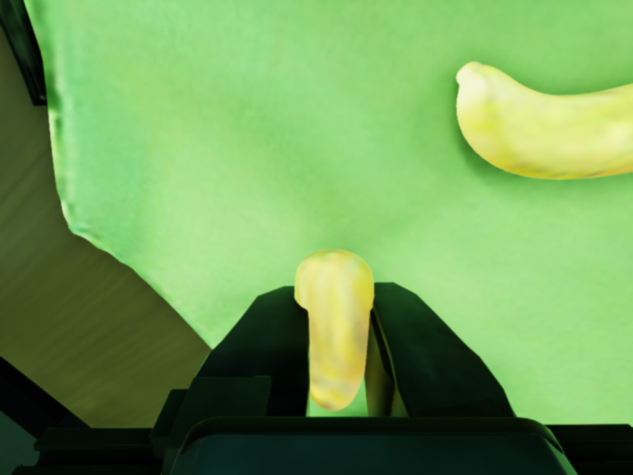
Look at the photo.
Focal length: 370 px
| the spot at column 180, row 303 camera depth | 5.5 inches |
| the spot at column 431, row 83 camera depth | 3.8 inches |
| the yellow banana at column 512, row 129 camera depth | 3.2 inches |
